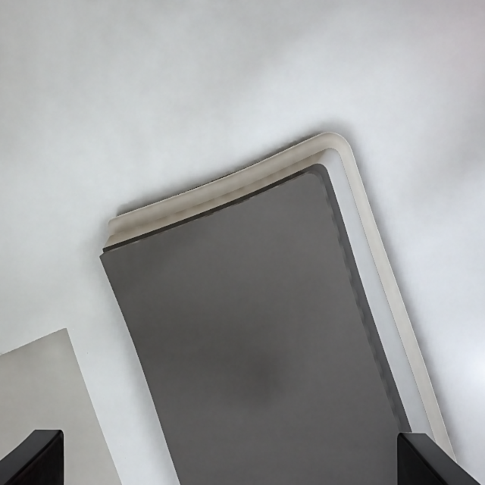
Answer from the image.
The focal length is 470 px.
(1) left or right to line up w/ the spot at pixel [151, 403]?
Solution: Left
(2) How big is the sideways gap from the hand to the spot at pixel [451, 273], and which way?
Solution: Right 0.081 m
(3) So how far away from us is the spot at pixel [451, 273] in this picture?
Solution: 0.175 m
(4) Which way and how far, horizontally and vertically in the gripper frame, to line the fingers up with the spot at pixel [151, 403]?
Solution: Left 0.036 m / down 0.011 m
